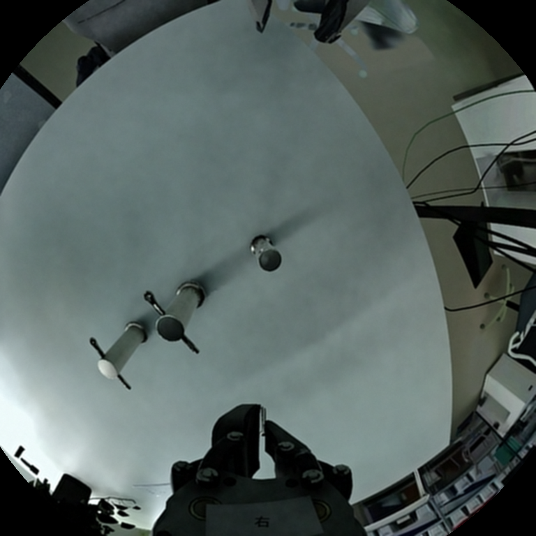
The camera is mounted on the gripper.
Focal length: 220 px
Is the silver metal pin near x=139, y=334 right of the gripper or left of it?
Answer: left
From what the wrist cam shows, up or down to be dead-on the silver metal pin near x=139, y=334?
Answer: up
